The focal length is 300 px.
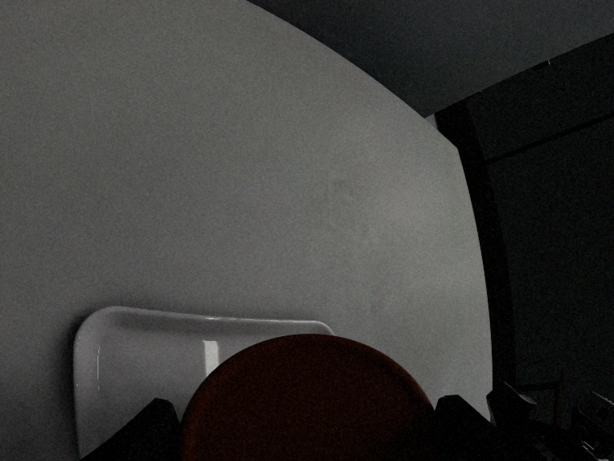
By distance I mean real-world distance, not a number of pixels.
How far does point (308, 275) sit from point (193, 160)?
0.422 ft

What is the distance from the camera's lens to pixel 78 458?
10.2 centimetres

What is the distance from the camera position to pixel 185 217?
0.629ft

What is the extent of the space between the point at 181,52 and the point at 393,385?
0.28 metres

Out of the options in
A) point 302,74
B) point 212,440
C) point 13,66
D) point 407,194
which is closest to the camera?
point 212,440

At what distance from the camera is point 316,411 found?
80 millimetres

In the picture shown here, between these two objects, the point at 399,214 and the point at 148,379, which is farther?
the point at 399,214

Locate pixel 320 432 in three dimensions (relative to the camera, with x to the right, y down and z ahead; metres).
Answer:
(0.004, 0.059, 0.075)

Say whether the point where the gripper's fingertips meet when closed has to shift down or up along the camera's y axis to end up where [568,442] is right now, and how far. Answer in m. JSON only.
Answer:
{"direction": "down", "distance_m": 0.130}

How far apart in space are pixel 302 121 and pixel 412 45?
0.41m

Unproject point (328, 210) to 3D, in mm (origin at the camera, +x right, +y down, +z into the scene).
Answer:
(21, -19, 285)

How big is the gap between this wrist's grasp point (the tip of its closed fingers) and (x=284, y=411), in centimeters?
1.0

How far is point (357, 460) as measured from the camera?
2.66 inches

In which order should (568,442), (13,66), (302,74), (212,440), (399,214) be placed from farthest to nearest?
(399,214) → (302,74) → (568,442) → (13,66) → (212,440)

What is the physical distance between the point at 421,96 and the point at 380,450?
30.12 inches

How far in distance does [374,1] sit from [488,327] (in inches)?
25.53

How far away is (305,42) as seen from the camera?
1.118 ft

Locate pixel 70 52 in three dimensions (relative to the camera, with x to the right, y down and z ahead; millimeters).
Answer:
(-176, -133, 150)

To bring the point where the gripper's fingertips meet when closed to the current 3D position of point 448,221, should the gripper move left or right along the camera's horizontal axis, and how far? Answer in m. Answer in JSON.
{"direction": "right", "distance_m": 0.240}

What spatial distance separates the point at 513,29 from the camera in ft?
1.39

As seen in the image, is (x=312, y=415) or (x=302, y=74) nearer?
(x=312, y=415)

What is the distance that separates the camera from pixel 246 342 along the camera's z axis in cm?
19.3

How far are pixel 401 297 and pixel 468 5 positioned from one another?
52.7 cm

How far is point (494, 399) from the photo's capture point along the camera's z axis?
199mm

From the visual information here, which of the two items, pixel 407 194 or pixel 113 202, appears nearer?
pixel 113 202

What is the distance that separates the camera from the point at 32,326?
11.1cm

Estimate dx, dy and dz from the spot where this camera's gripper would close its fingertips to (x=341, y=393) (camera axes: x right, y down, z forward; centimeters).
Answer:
(1.0, -1.0, 0.7)
